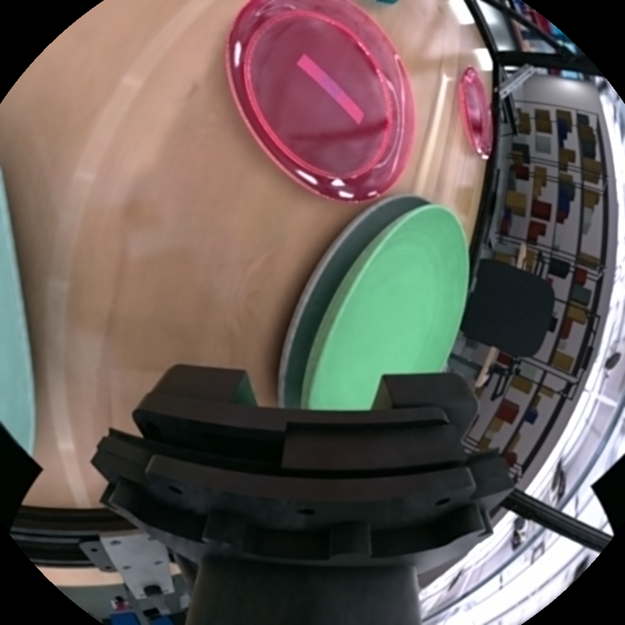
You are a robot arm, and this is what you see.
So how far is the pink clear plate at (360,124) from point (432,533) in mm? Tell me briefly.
roughly 200 millimetres
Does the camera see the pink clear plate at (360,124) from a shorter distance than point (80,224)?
Nope
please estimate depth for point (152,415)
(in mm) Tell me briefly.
Maybe 38 millimetres.
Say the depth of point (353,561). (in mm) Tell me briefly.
Estimated at 29 millimetres.
